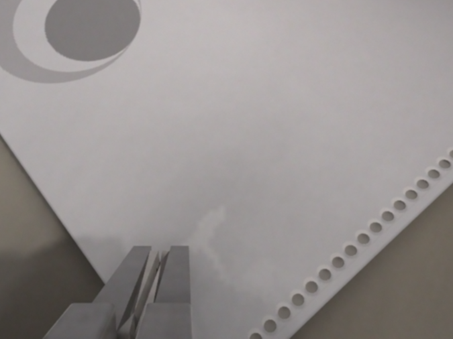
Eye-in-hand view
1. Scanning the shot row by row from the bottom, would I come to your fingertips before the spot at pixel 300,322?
No.
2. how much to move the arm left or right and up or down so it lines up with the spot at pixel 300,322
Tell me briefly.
Go 4.0 cm right and 2.5 cm down.
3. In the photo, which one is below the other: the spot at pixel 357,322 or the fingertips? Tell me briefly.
In the photo, the spot at pixel 357,322 is below the fingertips.
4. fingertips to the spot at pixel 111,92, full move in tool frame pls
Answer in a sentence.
The gripper should go 3.0 cm left, 4.5 cm up and 8.1 cm forward.
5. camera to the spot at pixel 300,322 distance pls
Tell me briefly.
Depth: 14.1 cm.
